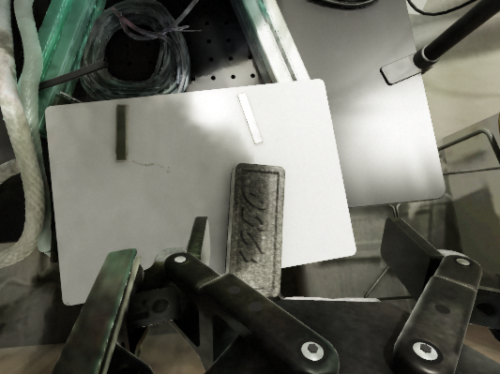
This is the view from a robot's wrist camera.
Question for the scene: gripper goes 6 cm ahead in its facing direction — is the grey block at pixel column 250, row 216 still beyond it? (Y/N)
Y.

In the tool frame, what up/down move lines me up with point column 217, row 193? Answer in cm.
4 cm down.

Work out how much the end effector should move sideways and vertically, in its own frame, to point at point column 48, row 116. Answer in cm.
22 cm left; 3 cm up.

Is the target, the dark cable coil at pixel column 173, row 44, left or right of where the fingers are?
Left.

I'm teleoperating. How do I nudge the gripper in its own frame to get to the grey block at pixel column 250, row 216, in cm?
2 cm left; 6 cm down; 12 cm forward.

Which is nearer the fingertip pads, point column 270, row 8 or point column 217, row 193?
Point column 217, row 193.

